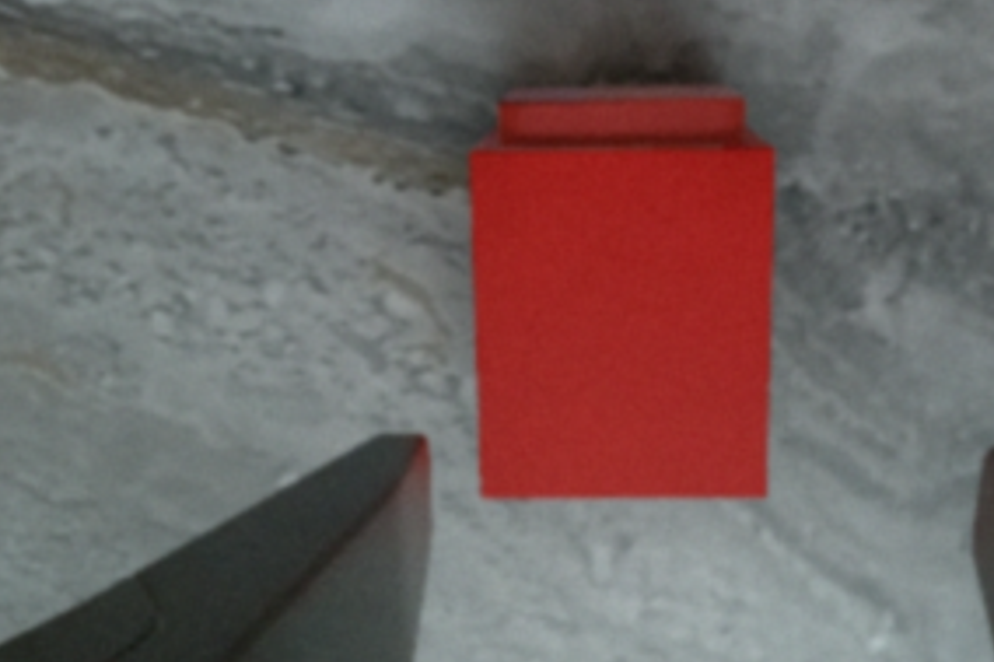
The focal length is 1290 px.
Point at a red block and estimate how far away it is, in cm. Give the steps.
Location: (579, 281)
Opposite edges: (621, 87), (621, 497)
Size in the image = 497 - 87 = 410 px
Physical size ≈ 4.4 cm
Depth = focal length * physical size / size in the image = 1290 * 4.4 / 410 = 13.8 cm
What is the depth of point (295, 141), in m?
0.165
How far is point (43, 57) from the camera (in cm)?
16.4
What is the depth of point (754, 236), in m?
0.135
